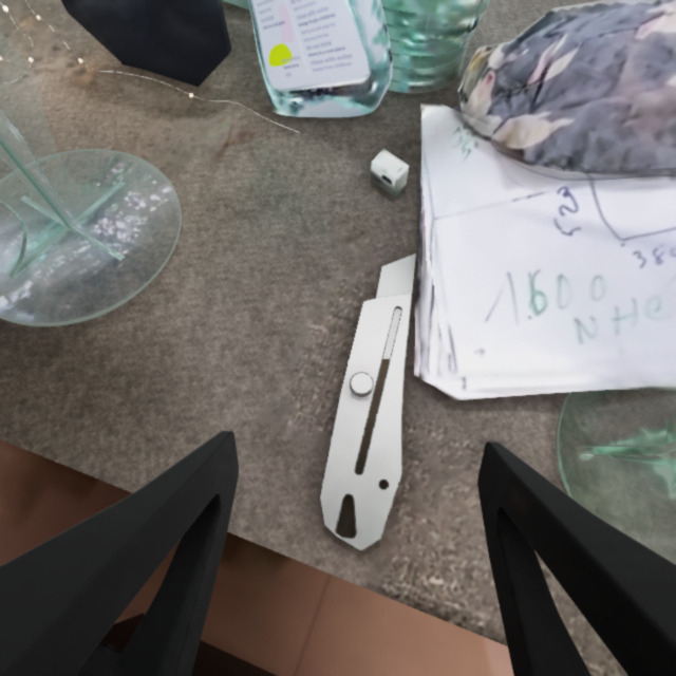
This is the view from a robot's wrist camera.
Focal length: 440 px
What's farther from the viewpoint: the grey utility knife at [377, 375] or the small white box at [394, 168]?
small white box
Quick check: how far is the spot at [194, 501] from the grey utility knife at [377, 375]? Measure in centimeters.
17.8
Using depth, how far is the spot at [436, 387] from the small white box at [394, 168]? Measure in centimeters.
15.8
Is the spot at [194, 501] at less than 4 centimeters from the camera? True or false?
False.
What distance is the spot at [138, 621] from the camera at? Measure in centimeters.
80.7
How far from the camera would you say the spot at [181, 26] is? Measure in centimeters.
33.0
